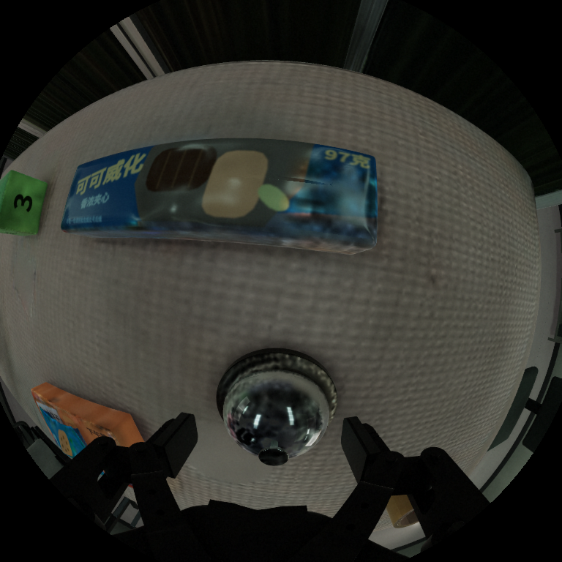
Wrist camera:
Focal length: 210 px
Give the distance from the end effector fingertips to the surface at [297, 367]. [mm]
About 42 mm
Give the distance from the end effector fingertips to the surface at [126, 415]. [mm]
About 147 mm
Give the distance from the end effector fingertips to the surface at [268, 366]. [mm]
About 39 mm
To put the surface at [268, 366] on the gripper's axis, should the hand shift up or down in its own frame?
Up
